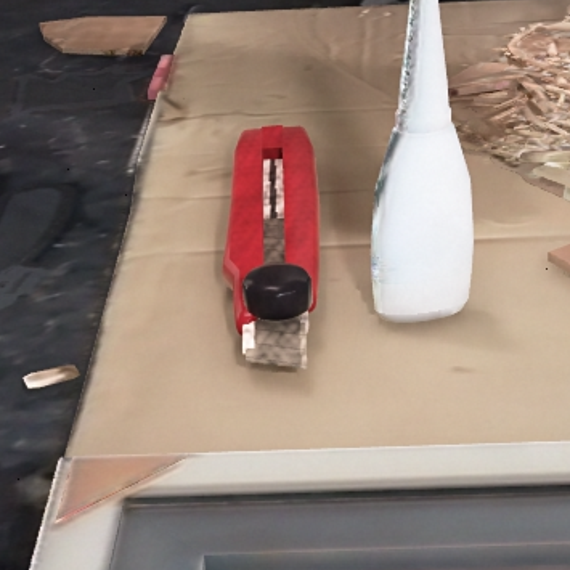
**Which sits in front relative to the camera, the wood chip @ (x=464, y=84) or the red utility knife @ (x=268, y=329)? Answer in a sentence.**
Comparing how far the wood chip @ (x=464, y=84) and the red utility knife @ (x=268, y=329) are from the camera, the nearer is the red utility knife.

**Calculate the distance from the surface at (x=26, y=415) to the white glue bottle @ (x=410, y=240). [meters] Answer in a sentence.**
The estimated distance from the white glue bottle @ (x=410, y=240) to the surface at (x=26, y=415) is 0.126 metres.

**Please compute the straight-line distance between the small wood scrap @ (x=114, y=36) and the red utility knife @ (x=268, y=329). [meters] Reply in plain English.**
Straight-line distance, the small wood scrap @ (x=114, y=36) to the red utility knife @ (x=268, y=329): 0.293 metres.

